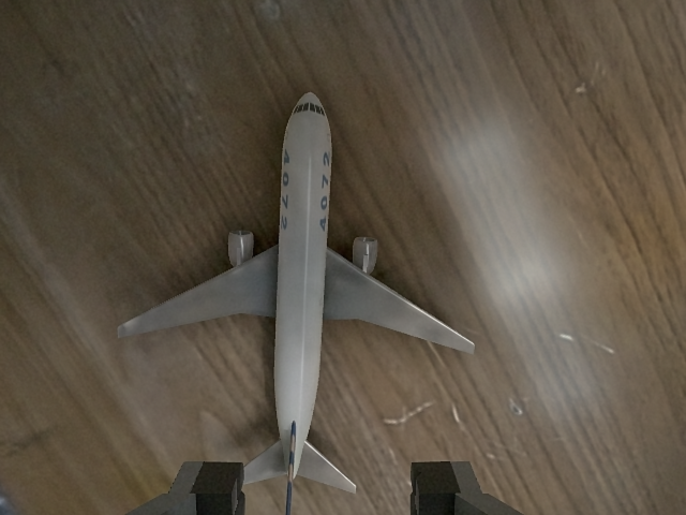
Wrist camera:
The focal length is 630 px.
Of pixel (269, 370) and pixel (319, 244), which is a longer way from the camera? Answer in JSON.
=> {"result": "pixel (269, 370)"}
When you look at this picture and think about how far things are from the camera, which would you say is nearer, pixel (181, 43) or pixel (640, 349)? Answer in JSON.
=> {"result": "pixel (181, 43)"}
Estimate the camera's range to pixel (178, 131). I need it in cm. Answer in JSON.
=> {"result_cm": 22.4}
